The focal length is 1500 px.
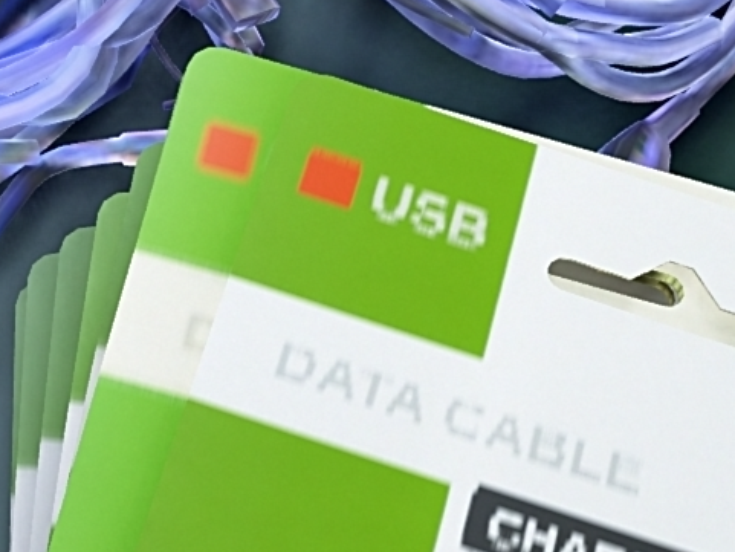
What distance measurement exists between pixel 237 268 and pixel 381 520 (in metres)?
0.034

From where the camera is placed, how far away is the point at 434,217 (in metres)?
0.184

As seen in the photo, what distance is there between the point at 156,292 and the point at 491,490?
1.77 inches

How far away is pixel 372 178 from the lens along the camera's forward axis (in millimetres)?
185

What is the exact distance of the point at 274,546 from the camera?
16.2 cm

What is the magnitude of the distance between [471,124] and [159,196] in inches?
1.59

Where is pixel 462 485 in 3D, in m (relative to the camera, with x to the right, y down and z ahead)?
(0.011, 0.024, 0.169)

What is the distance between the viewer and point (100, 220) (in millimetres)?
189

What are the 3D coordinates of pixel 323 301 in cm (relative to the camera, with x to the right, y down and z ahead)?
(-0.5, 0.3, 17.6)

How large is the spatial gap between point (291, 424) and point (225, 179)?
0.033 m

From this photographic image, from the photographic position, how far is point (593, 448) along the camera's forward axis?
0.174 m

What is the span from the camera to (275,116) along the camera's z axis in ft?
0.620

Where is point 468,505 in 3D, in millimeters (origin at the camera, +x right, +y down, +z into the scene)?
(11, 26, 168)

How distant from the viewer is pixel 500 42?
8.50 inches

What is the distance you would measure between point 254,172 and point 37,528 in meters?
0.051

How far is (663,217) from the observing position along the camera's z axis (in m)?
0.190

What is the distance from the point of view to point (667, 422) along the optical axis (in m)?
0.178
